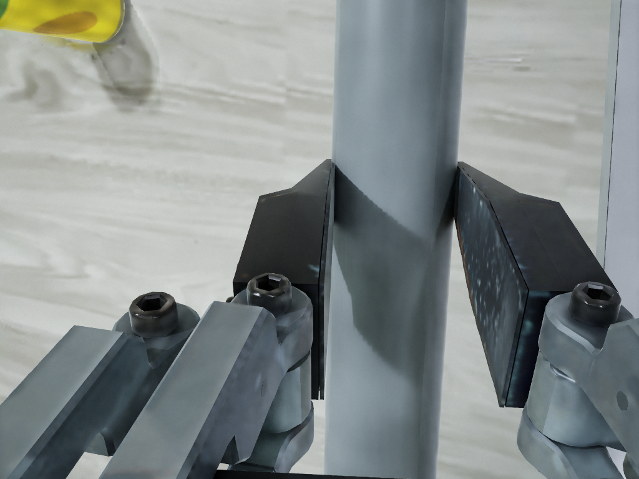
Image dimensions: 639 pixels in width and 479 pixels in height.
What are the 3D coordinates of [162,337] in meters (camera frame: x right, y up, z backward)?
(-0.017, -0.011, -0.067)

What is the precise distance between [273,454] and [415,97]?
0.231 ft

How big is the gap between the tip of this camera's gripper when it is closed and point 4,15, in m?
0.436

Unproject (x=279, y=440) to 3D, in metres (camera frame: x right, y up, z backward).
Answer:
(-0.005, -0.025, -0.076)

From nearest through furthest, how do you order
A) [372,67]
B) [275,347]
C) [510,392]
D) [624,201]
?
[275,347]
[510,392]
[372,67]
[624,201]

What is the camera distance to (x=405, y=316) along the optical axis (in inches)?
4.83

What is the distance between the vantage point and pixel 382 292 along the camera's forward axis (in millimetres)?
122

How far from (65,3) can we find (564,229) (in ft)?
1.646

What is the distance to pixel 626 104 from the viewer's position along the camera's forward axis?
0.566ft

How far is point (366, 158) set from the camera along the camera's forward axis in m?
0.118

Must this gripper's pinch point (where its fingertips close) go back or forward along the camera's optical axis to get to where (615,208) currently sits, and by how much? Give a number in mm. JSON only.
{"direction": "forward", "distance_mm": 44}

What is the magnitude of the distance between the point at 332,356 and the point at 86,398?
86mm

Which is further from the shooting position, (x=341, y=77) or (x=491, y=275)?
(x=341, y=77)

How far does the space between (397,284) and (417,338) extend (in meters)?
0.013

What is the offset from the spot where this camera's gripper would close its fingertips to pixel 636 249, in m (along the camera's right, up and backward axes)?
(0.077, -0.018, -0.044)

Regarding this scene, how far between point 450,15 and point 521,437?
0.249 ft

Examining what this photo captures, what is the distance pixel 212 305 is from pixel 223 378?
0.011 metres

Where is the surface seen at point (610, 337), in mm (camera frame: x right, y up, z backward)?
(29, -10, -61)

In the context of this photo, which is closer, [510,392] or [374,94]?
[510,392]

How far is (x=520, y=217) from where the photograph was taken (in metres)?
0.094

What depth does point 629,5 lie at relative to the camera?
0.168 metres

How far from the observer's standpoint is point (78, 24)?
0.510 metres

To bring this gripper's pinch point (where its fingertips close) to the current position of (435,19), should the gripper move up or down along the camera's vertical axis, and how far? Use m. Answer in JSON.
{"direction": "up", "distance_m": 0.026}

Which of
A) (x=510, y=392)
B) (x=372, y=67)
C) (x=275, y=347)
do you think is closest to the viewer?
(x=275, y=347)

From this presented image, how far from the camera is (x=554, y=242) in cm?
8.7

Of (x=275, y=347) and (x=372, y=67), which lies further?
(x=372, y=67)

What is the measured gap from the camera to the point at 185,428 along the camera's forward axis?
4.6cm
